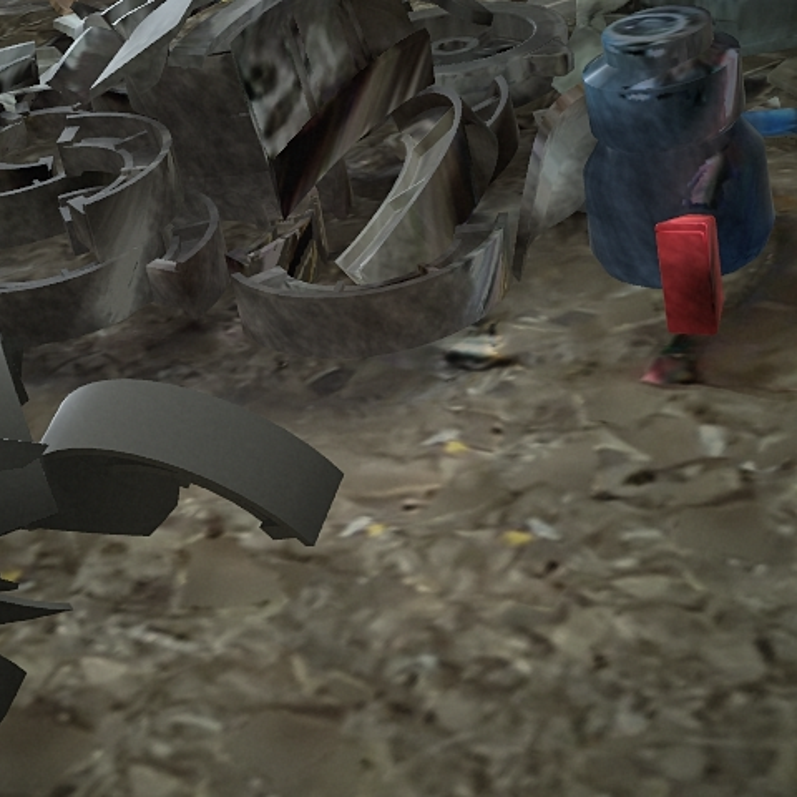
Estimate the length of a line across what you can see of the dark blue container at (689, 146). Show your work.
Real span ≈ 7.0 cm
Opposite edges: (594, 146), (765, 146)
Apparent span = 765 - 594 = 171 px
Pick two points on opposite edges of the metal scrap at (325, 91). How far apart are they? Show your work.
Real span ≈ 7.7 cm
Opposite edges: (257, 17), (364, 134)
Apparent span = √((364 - 257)² + (134 - 17)²) = 159 px
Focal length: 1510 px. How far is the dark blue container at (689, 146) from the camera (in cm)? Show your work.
Depth = focal length · real span / apparent span = 1510 · 7.0 / 171 = 61.8 cm
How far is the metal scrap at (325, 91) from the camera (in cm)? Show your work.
Depth = focal length · real span / apparent span = 1510 · 7.7 / 159 = 73.1 cm
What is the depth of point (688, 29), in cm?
60.4
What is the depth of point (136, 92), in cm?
78.2
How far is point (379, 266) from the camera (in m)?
0.674
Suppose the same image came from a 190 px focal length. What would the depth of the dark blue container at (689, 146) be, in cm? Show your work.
Depth = focal length · real span / apparent span = 190 · 7.0 / 171 = 7.8 cm
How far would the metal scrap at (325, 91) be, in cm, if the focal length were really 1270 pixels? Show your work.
Depth = focal length · real span / apparent span = 1270 · 7.7 / 159 = 61.5 cm
